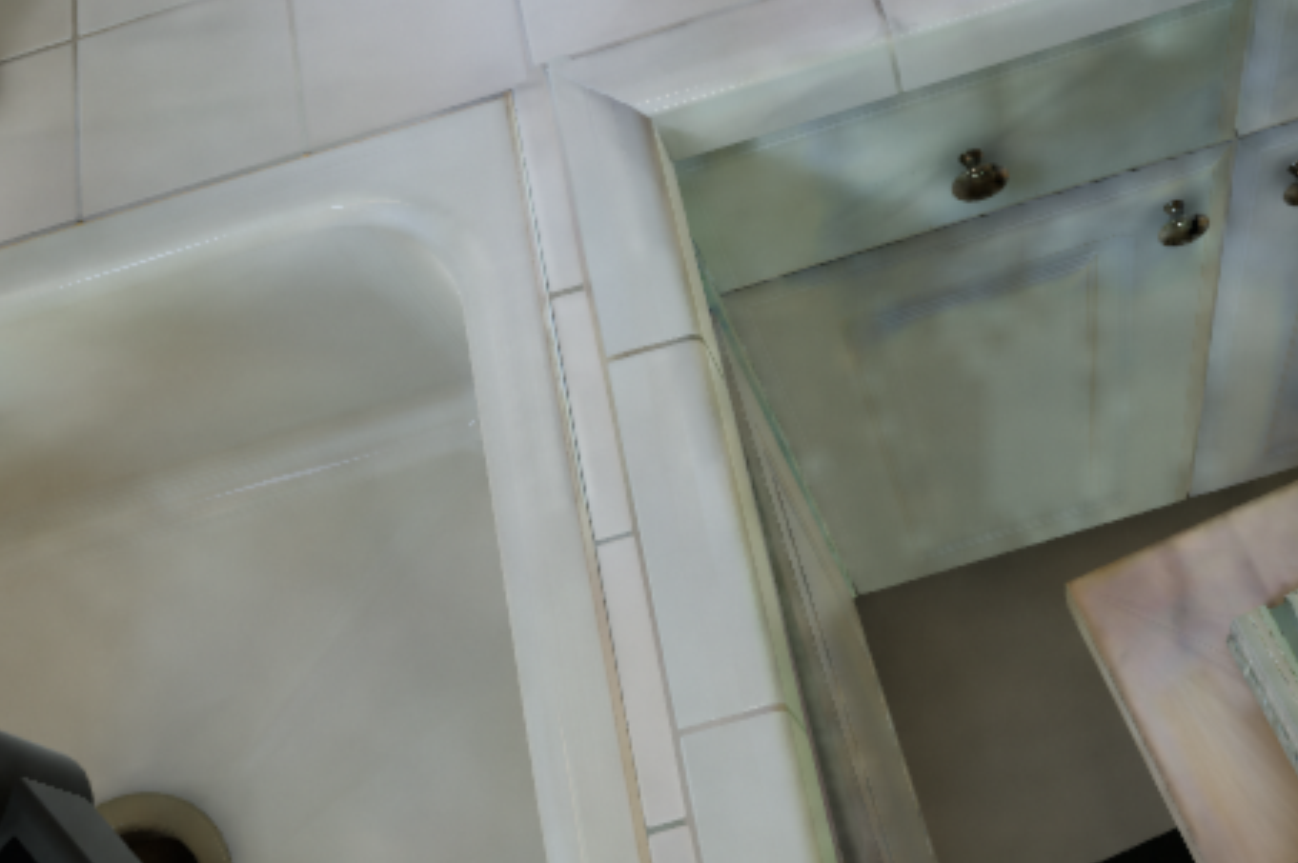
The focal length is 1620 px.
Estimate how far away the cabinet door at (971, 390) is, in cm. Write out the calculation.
Actual size ≈ 30.0 cm
Edges: (789, 445), (1208, 319)
Size in the image = √((1208 - 789)² + (445 - 319)²) = 438 px
Depth = focal length · actual size / size in the image = 1620 · 30.0 / 438 = 111.0 cm
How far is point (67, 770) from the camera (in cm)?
27.1
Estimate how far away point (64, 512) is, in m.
0.890
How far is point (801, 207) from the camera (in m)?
0.850
